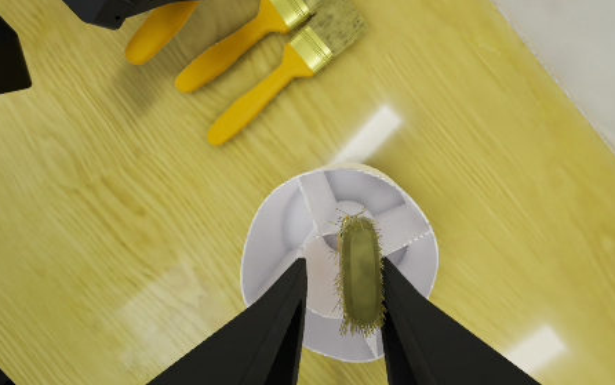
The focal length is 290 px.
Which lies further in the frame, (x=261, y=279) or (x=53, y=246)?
(x=53, y=246)

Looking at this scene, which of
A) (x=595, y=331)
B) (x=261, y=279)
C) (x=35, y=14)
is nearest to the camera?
(x=261, y=279)

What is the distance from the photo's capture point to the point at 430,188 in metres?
0.261

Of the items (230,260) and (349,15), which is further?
(230,260)

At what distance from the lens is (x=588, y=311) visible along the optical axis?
0.246m

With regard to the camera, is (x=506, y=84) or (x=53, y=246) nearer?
(x=506, y=84)

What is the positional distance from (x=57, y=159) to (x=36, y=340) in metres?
0.187

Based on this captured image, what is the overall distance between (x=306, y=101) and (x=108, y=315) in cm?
29.3

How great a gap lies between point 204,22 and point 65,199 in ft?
0.721

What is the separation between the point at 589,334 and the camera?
24.9 cm

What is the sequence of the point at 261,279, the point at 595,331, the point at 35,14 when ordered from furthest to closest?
the point at 35,14, the point at 595,331, the point at 261,279

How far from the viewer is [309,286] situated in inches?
7.62

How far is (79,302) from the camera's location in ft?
1.140

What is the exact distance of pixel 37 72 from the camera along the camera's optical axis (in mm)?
322

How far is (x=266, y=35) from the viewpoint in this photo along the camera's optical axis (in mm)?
274

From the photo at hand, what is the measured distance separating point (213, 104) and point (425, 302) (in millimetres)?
273

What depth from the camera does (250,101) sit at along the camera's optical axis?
0.898 ft

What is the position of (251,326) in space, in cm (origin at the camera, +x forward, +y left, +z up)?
(7.0, 1.1, -2.9)

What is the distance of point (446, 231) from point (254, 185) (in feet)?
0.620

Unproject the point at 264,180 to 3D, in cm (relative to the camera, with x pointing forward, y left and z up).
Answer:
(29.3, 3.7, 1.3)

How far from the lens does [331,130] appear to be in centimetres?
27.3

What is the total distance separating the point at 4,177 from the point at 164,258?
0.175 m

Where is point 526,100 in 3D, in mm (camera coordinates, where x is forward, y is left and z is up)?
(233, -201, 85)
